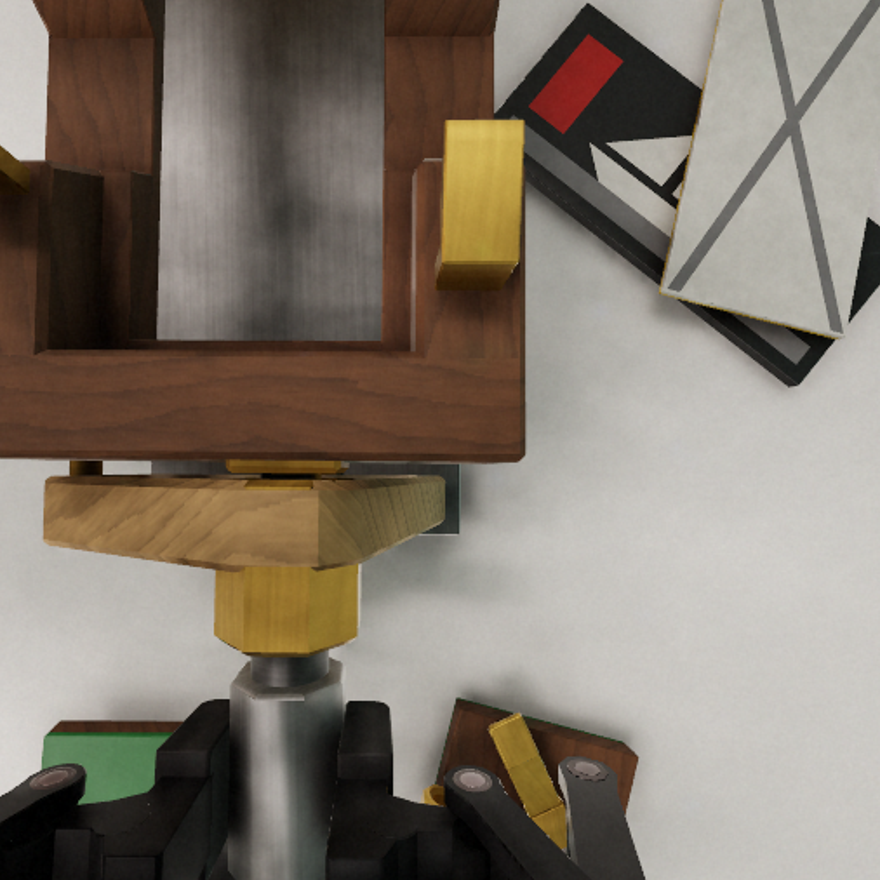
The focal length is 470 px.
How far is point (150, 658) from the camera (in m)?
0.147
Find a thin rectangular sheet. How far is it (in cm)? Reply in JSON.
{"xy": [769, 169], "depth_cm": 14.2}
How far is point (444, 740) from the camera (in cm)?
14.5
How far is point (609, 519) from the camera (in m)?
0.147
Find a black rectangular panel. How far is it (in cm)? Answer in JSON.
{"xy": [588, 106], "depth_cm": 14.7}
